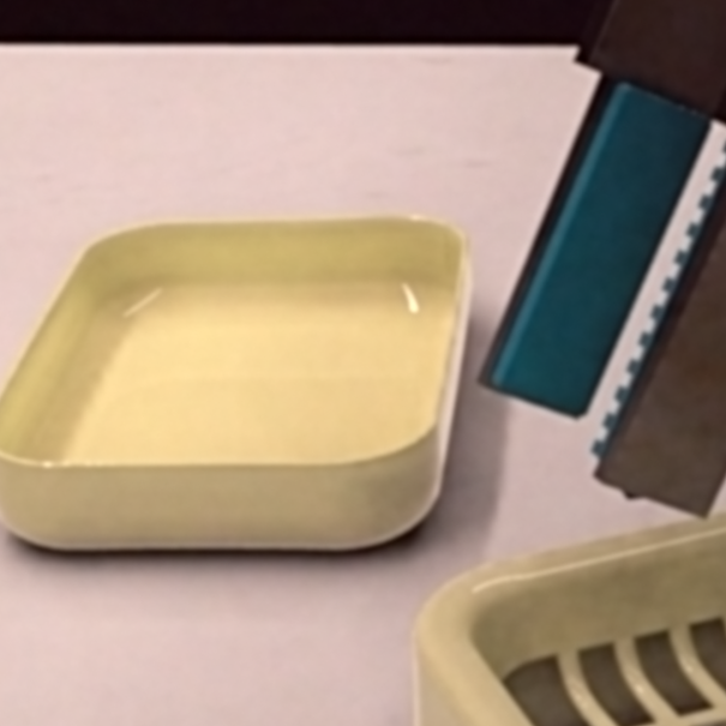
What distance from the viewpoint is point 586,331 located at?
358mm

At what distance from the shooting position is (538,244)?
1.172ft

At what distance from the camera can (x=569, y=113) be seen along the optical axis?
2.096 ft

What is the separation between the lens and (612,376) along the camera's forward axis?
1.584 feet

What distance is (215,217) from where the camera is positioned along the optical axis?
583 millimetres

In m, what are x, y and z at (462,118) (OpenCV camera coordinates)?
(0.027, -0.066, 0.641)

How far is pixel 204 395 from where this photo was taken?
0.482m

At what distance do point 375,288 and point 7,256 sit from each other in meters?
0.101

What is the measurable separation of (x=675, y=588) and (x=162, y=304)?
0.201 meters

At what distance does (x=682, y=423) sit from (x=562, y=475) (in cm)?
12.5

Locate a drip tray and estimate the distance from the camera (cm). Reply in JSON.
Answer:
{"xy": [166, 412], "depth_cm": 47.5}

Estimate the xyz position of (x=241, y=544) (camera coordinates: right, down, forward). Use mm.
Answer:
(-21, 32, 418)

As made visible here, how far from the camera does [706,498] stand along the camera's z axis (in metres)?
0.324

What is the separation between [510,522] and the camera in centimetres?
42.8
